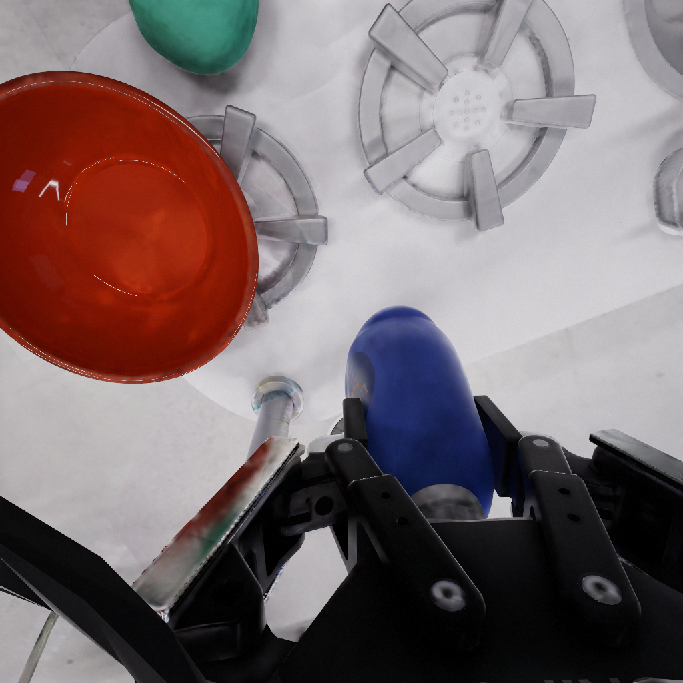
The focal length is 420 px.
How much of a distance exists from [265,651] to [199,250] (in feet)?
0.785

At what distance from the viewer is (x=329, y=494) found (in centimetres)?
11.9

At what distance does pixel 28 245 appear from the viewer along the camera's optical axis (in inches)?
9.81

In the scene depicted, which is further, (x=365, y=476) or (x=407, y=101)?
(x=407, y=101)

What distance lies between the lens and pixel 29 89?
190mm

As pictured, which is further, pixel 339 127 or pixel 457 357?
pixel 339 127

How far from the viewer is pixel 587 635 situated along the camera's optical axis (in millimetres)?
68

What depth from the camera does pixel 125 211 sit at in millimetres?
259

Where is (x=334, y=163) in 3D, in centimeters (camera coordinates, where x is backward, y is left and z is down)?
(-27.7, 0.5, -11.7)

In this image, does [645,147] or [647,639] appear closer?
[647,639]

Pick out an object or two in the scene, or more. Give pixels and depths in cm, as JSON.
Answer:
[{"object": "red bowl", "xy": [94, 197], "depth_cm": 25.6}]

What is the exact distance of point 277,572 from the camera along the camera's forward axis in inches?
4.46

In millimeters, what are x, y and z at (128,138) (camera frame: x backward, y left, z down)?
(-233, 118, -112)

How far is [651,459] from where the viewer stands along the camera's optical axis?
0.108 m

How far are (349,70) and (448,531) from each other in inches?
10.33

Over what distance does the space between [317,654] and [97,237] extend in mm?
274

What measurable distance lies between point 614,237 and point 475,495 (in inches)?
10.38

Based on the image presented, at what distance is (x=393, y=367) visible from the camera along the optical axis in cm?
15.3
